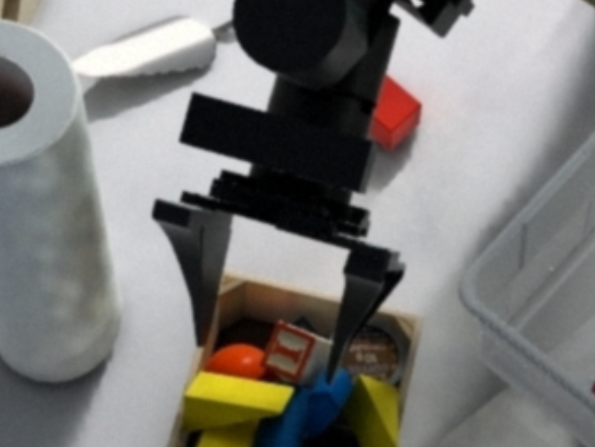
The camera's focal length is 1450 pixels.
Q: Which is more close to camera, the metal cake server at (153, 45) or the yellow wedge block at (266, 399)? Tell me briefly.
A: It looks like the yellow wedge block is nearer.
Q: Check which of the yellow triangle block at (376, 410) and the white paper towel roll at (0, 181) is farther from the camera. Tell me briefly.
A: Probably the yellow triangle block.
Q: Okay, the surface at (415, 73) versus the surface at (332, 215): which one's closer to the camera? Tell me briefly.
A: The closer one is the surface at (332, 215).
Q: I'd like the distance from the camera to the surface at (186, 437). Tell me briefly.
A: Close to 91.0 cm.
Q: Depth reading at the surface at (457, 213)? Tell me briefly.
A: Close to 100.3 cm.
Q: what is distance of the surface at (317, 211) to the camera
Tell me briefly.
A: Close to 73.2 cm.
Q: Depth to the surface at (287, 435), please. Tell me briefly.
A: 86.0 cm or so.
